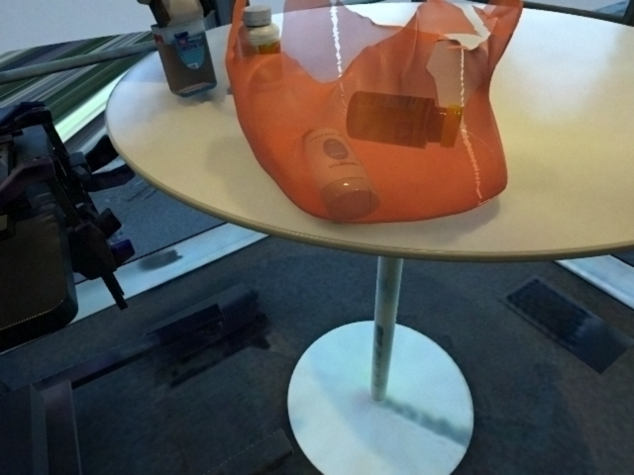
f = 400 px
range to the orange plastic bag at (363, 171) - 0.28 metres
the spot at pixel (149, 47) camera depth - 1.33 metres
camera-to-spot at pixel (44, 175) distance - 0.45 metres
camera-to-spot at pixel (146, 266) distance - 1.85 metres
